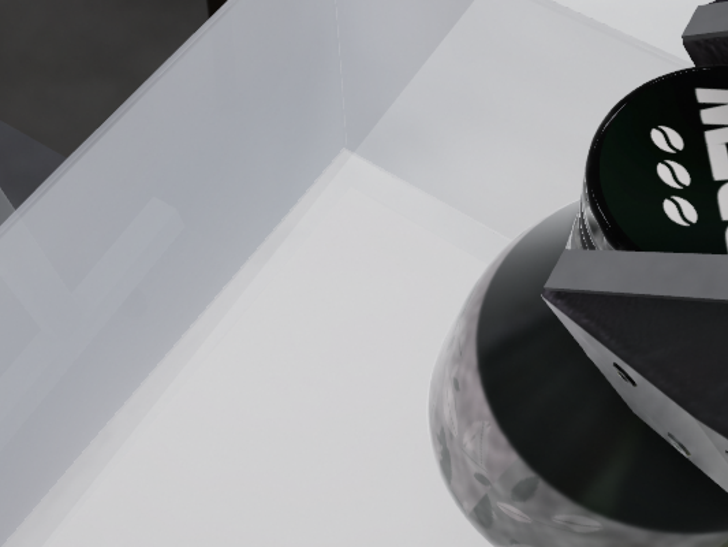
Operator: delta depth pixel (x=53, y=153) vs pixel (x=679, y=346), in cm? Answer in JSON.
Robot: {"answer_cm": 120.8}
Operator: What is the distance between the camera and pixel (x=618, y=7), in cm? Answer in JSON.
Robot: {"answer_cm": 35.2}
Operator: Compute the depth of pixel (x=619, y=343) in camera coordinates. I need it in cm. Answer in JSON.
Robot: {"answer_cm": 12.9}
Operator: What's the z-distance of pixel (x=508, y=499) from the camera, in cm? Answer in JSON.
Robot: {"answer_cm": 18.5}
